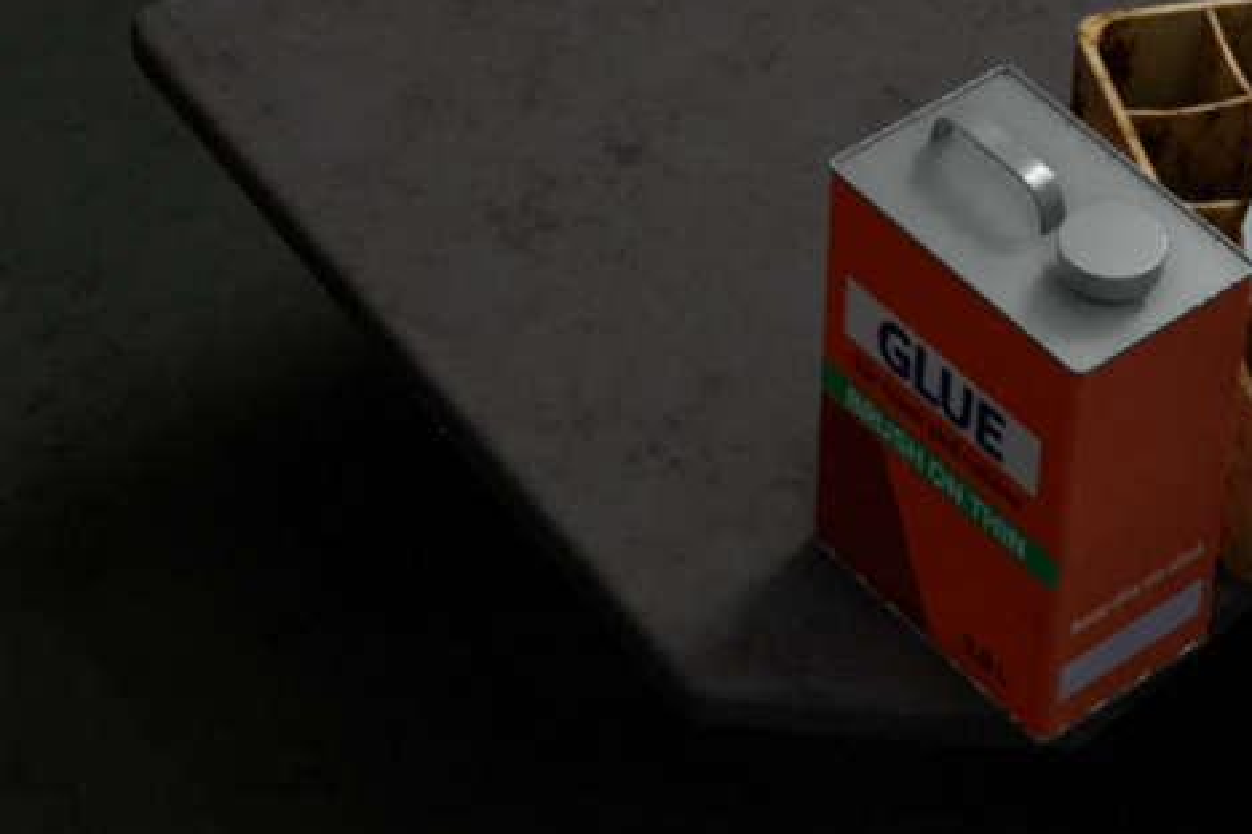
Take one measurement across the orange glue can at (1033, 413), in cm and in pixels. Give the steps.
Physical span ~ 30.0 cm
Edges: (1020, 729), (1048, 95)
Span in the image = sqrt((1048 - 1020)**2 + (729 - 95)**2) = 635 px
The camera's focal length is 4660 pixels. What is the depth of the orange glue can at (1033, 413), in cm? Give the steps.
Distance from the camera = focal length * physical span / span in the image = 4660 * 30.0 / 635 = 220.2 cm
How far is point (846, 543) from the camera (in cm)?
224.6
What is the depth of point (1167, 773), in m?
2.625
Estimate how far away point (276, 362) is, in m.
2.833
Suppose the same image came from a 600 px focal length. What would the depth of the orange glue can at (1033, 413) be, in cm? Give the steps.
Distance from the camera = focal length * physical span / span in the image = 600 * 30.0 / 635 = 28.3 cm
